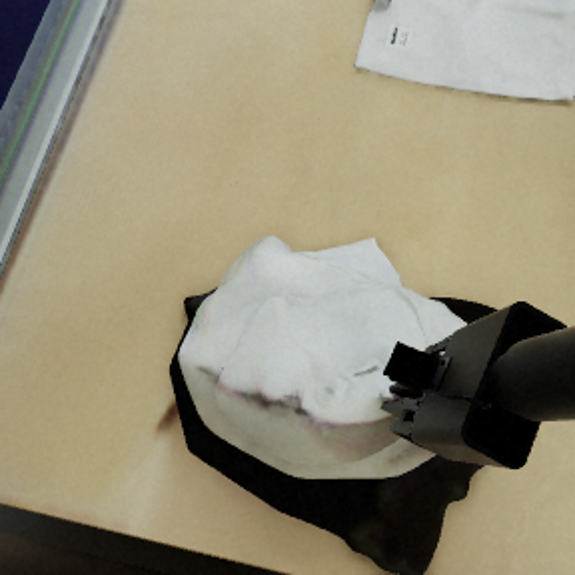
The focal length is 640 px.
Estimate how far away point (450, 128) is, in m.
0.852
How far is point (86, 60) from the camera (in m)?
0.909
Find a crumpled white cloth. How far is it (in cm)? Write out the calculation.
Pixel: (318, 416)
Opposite edges: (294, 463), (342, 291)
Span in the image = √((342 − 294)² + (463 − 291)²) = 179 px
Physical span ≈ 18.1 cm
Distance from the camera = focal length × physical span / span in the image = 640 × 18.1 / 179 = 64.7 cm
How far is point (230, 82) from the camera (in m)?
0.881
